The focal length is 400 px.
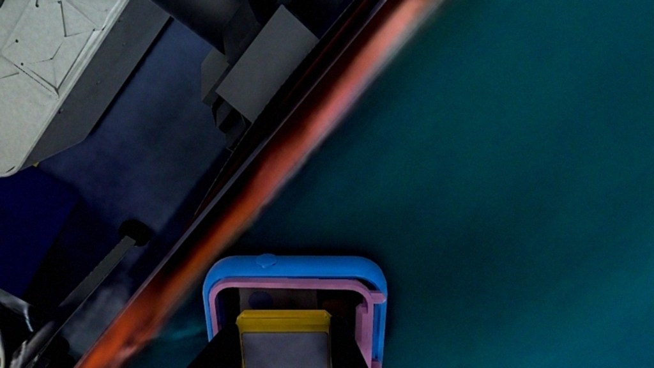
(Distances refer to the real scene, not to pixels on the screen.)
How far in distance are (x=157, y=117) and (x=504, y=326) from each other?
0.847 meters

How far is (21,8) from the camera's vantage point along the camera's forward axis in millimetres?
545

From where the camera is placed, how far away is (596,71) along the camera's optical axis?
89mm

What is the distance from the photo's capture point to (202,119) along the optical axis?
2.756ft

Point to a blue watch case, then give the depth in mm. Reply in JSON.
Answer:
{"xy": [298, 267], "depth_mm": 97}

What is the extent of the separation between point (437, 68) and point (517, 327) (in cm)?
7.7

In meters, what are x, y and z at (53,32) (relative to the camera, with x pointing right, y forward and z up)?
(-0.375, 0.553, 0.208)

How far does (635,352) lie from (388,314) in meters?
0.075

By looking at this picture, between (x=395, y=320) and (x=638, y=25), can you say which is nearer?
(x=638, y=25)

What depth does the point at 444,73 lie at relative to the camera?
0.089m

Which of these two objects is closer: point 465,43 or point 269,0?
point 465,43

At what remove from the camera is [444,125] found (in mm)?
93

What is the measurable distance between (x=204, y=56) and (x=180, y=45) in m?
0.049

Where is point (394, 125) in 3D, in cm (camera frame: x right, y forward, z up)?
(1.6, 9.3, 1.4)

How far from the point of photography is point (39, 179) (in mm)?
849

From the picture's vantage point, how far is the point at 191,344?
0.117 meters

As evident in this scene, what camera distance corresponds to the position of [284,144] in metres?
0.100

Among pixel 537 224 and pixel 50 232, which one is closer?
pixel 537 224
